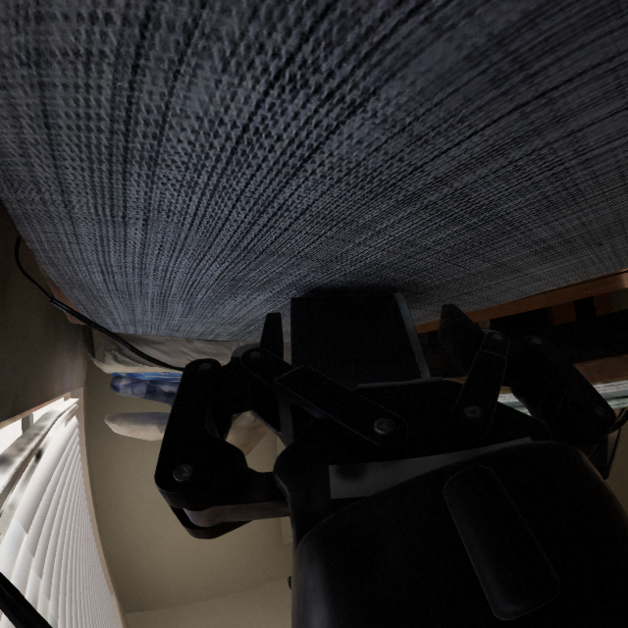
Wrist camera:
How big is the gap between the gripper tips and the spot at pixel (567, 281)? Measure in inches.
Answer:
The fingertips are 6.6 inches from the spot at pixel (567, 281).
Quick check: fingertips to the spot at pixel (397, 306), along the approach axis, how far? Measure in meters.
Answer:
0.011 meters along the approach axis.
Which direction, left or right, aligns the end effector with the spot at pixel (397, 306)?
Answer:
Right for the spot at pixel (397, 306).
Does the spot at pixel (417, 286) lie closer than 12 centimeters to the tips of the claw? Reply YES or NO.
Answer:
YES
